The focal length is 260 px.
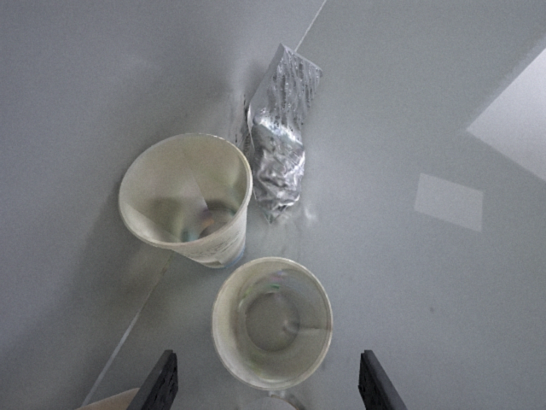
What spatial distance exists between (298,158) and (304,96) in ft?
0.313

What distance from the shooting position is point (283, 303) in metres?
0.264

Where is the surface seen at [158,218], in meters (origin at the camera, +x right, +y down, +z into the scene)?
(-0.097, 0.011, 0.217)

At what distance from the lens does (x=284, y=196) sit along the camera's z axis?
0.312 meters

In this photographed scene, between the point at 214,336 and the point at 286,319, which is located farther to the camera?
the point at 286,319

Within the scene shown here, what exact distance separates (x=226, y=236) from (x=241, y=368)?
0.092 m

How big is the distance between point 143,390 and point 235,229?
4.07 inches

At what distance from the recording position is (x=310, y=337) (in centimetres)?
21.0

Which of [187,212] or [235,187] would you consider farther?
[187,212]

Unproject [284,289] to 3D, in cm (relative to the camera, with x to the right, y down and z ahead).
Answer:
(1.1, 8.3, 25.3)

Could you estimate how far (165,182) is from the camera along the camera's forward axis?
219 millimetres

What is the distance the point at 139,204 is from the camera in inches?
7.57

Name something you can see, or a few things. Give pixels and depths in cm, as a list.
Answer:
- crumpled silver foil bag (295, 89): 31.7 cm
- tall white paper cup (179, 178): 22.8 cm

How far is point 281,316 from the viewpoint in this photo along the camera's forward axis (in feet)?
0.848

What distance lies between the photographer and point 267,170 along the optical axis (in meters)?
0.310

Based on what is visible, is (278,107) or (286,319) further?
(278,107)

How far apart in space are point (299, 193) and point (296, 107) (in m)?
0.119

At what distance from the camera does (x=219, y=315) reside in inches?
7.58
